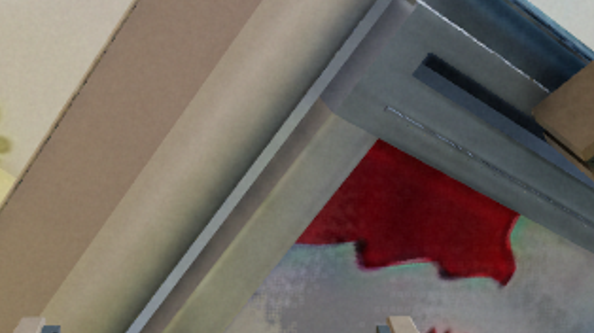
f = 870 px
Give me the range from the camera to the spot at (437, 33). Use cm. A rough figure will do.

It's 20 cm away.

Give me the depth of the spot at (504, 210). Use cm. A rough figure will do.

Looks like 24 cm.

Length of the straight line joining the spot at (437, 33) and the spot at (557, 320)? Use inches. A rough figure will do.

I get 5 in.

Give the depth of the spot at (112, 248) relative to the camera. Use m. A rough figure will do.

Maybe 0.22 m.

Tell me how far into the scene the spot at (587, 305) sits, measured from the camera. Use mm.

Looks like 287 mm.

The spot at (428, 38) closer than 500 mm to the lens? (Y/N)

Y

